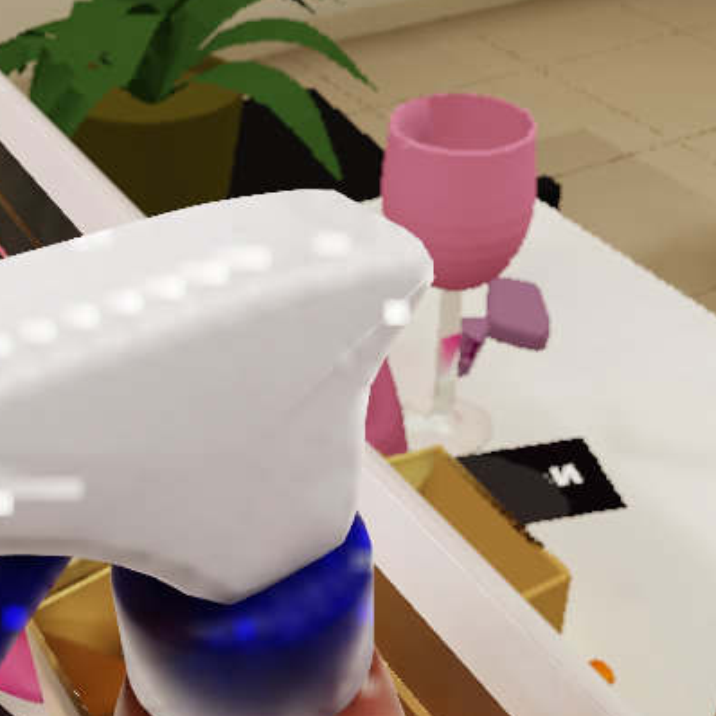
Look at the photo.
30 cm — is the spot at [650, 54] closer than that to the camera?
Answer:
Yes.
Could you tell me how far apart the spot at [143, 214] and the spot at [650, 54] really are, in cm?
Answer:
Approx. 24 cm.
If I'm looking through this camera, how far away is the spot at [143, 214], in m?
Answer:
Approx. 0.39 m.
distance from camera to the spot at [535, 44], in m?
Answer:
Approx. 0.20 m.
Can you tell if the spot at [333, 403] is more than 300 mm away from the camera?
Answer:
No.
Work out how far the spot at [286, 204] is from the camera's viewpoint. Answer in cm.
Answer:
Approx. 13 cm.
